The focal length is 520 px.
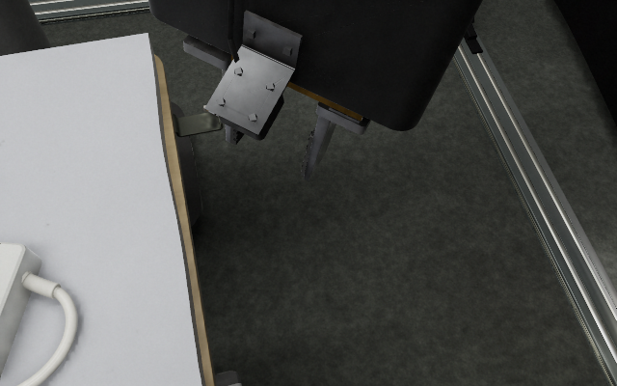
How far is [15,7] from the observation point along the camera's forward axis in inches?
27.38

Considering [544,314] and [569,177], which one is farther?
[569,177]

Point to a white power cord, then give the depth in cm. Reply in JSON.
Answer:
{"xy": [68, 303], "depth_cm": 33.2}

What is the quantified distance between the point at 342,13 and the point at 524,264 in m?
0.990

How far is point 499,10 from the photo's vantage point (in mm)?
1466

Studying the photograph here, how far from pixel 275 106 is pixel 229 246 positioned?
864 mm

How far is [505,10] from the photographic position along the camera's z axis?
146.7 cm

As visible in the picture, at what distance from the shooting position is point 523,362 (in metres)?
0.963

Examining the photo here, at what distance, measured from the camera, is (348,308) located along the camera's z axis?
1006 mm

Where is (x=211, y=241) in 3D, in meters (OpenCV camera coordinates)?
(-0.200, 0.100, 1.070)

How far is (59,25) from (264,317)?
3.206 ft

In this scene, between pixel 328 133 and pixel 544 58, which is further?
pixel 544 58

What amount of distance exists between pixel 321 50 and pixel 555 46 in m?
1.391

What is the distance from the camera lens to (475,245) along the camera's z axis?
1084mm

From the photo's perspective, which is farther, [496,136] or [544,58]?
[544,58]

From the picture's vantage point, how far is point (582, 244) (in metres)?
1.071

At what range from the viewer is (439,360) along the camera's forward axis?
960 millimetres

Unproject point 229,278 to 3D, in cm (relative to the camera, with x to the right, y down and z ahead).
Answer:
(-15.6, 17.0, 103.0)
